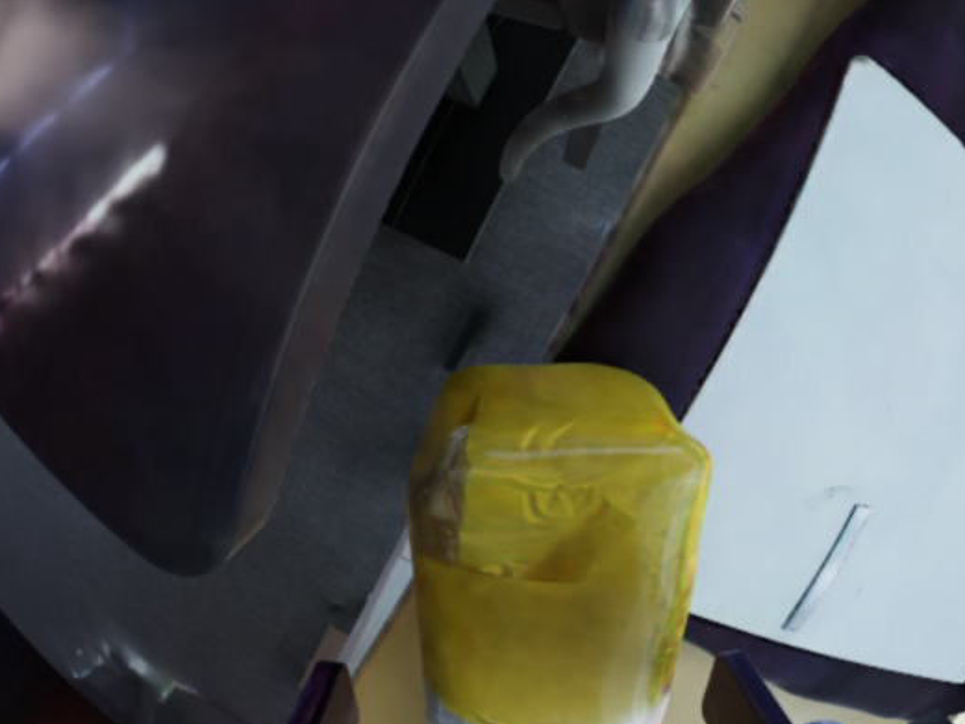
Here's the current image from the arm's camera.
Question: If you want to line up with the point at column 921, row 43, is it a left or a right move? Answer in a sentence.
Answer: I'd say right.

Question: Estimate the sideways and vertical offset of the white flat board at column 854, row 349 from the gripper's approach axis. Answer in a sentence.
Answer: It's 0.106 m to the right and 0.076 m up.

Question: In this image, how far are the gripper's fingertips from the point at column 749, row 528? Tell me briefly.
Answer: Around 0.086 m to the point at column 749, row 528.

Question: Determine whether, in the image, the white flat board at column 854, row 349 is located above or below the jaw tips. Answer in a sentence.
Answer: The white flat board at column 854, row 349 appears above the jaw tips in the image.

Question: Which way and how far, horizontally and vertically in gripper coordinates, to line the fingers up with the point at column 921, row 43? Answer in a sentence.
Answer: In the tool frame, pointing the fingers straight at the point at column 921, row 43 calls for a shift of 0.144 m to the right and 0.186 m up.

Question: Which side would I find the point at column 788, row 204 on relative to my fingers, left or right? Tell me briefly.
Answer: Right, judging by the image.

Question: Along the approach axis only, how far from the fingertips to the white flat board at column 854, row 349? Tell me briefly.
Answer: Estimated 0.030 m.

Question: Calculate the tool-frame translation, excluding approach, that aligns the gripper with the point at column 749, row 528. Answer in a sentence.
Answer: The alignment correction needed for the point at column 749, row 528 in the end effector's frame is 0.076 m to the right and 0.015 m up.

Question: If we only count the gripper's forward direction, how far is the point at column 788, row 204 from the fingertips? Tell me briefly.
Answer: 0.030 m along the approach axis.

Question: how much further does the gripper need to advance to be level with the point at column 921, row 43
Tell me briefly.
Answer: 0.014 m ahead.

